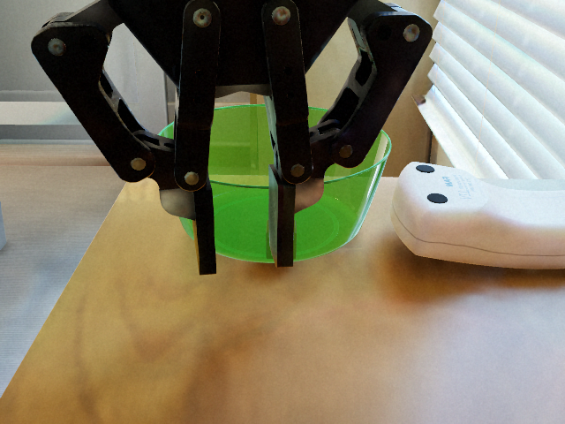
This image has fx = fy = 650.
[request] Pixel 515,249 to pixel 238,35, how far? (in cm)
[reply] 16.6 centimeters
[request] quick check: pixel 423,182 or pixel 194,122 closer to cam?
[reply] Pixel 194,122
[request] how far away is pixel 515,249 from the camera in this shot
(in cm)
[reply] 30.1 centimeters
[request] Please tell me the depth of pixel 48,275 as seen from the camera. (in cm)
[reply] 173.2 centimeters
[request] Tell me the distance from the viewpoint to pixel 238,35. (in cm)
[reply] 21.8 centimeters
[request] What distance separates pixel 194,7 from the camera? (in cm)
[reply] 20.6 centimeters
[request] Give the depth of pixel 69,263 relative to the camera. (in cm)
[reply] 178.6 centimeters
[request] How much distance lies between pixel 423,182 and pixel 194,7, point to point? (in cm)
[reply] 15.3 centimeters
